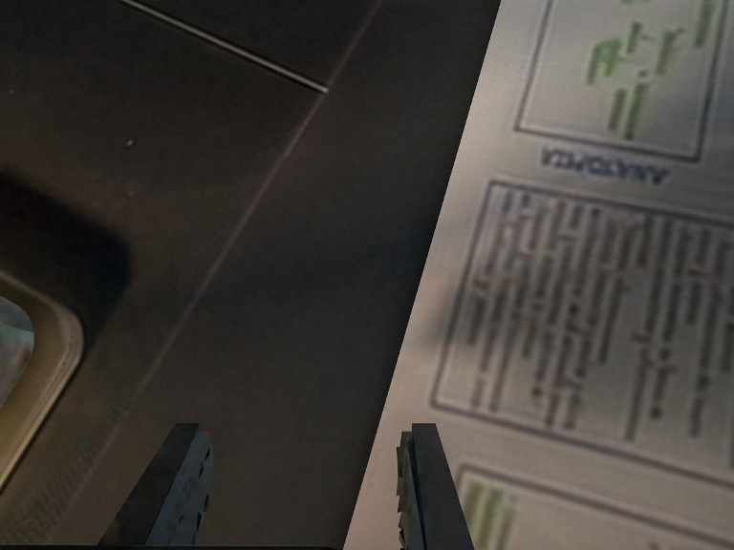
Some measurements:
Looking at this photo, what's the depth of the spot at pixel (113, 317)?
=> That's 7.2 inches.
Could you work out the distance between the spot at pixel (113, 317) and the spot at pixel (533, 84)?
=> About 6.1 inches, straight-line.
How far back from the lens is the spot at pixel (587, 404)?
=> 5.8 inches or so.
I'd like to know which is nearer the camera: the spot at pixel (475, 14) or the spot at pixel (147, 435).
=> The nearer one is the spot at pixel (147, 435).
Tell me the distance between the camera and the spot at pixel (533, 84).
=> Maybe 7.0 inches.
